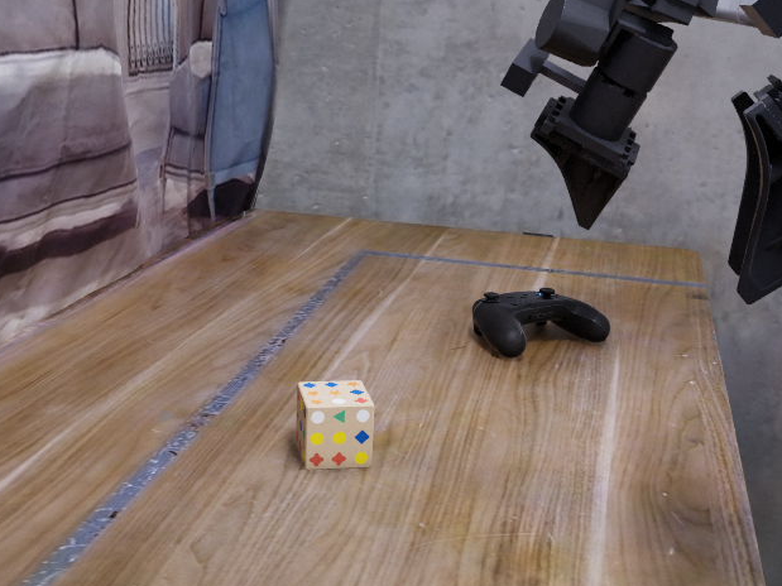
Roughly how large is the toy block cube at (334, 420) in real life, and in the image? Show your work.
Actual size ≈ 7.5 cm
Endpoints: (334, 381), (334, 468)
Apparent size = 468 - 381 = 87 px
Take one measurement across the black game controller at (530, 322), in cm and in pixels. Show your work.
Actual size ≈ 15.1 cm
Endpoints: (473, 327), (606, 317)
Apparent size = √((606 - 473)² + (327 - 317)²) = 133 px
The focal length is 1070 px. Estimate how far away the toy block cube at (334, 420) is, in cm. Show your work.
Distance = focal length × actual size / apparent size = 1070 × 7.5 / 87 = 92.2 cm
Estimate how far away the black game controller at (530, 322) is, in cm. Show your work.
Distance = focal length × actual size / apparent size = 1070 × 15.1 / 133 = 121.5 cm
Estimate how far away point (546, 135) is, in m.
1.044
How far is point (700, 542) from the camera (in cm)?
78.5
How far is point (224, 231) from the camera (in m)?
1.693
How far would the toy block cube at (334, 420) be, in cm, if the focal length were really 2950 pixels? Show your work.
Distance = focal length × actual size / apparent size = 2950 × 7.5 / 87 = 254.3 cm
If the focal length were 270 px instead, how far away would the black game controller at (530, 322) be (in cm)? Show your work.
Distance = focal length × actual size / apparent size = 270 × 15.1 / 133 = 30.7 cm
